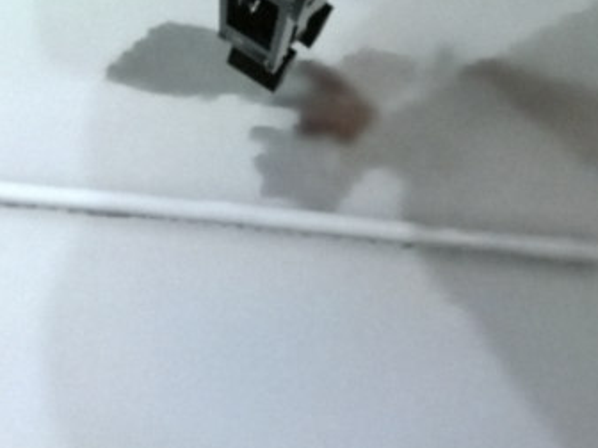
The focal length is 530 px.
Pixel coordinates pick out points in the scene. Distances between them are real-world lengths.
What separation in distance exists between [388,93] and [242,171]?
0.069 meters

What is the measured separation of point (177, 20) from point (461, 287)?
203mm

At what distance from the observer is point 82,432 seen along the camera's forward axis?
0.165 meters

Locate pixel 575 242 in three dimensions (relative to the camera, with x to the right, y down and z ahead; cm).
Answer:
(8.8, 0.6, 15.4)

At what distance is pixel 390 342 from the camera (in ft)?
0.519

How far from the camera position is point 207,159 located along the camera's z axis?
21.7 centimetres

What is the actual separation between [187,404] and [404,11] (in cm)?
19.8

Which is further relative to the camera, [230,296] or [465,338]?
[230,296]

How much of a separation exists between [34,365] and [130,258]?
3.8 centimetres

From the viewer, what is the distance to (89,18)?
293 millimetres

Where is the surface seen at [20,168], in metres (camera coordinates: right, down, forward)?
(-0.100, -0.024, 0.233)

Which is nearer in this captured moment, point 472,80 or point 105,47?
point 472,80

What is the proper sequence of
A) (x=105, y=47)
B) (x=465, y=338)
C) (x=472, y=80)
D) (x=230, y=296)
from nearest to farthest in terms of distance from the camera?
(x=465, y=338), (x=230, y=296), (x=472, y=80), (x=105, y=47)

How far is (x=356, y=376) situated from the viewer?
0.509 ft

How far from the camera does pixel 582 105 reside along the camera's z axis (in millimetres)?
196

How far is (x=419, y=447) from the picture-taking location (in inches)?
5.53

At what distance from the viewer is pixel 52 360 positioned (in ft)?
0.590
